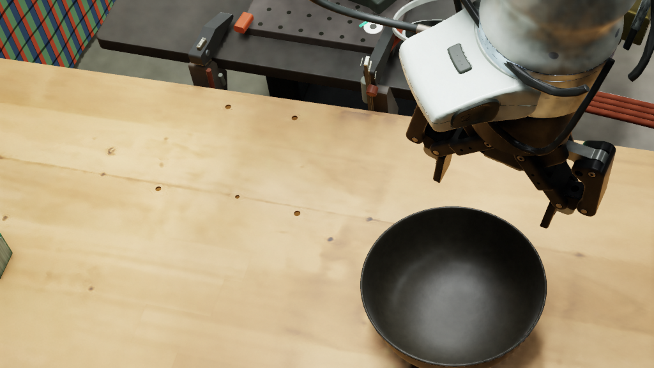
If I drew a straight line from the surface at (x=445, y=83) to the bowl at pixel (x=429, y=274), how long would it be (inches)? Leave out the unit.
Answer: 16.5
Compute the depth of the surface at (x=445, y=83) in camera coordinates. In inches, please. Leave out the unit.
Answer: 25.3
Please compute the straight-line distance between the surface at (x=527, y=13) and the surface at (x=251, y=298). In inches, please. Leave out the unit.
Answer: 21.2
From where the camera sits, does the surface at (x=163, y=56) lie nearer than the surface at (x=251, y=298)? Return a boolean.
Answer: False
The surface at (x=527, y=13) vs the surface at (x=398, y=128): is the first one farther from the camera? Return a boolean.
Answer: False
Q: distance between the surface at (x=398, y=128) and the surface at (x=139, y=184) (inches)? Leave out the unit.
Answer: 11.5
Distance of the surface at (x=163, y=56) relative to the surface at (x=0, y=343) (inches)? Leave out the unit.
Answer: 15.8
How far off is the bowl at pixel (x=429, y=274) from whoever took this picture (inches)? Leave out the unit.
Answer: 40.6
